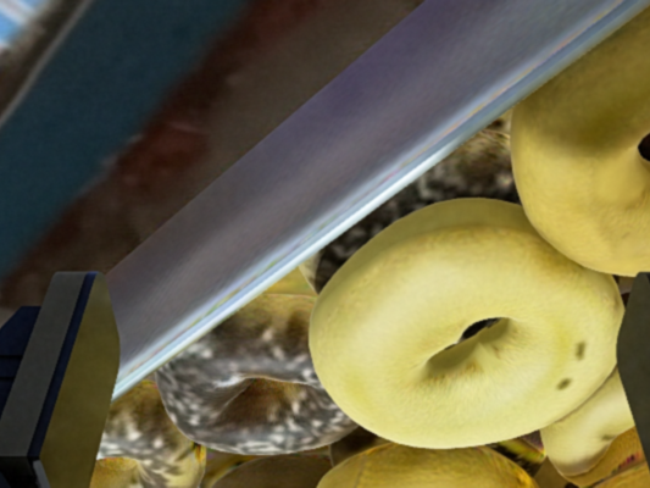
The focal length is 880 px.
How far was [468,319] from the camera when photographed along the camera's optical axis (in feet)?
0.70

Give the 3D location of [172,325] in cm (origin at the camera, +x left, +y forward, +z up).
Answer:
(4.1, 23.6, -2.2)

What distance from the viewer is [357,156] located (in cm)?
21.3

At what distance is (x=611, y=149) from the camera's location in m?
0.18

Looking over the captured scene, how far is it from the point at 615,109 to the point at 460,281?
54 mm

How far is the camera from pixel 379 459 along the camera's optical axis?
0.902 feet

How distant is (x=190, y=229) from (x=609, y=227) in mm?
127

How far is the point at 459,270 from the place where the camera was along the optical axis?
20.4cm

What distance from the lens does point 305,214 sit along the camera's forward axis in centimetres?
21.6

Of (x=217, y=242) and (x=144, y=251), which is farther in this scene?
(x=144, y=251)

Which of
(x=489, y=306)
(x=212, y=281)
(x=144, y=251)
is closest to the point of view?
(x=489, y=306)

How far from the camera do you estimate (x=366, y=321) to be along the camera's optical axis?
213 mm

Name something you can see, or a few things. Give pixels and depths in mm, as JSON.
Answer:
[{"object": "yellow donut", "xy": [556, 323], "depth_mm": 217}]

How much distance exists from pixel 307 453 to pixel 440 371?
4.44 inches

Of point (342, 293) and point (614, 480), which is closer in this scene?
point (342, 293)

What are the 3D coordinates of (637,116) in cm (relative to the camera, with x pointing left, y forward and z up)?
(-6.2, 17.5, 2.5)

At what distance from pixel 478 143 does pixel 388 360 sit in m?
0.06

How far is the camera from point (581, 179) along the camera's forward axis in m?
0.19
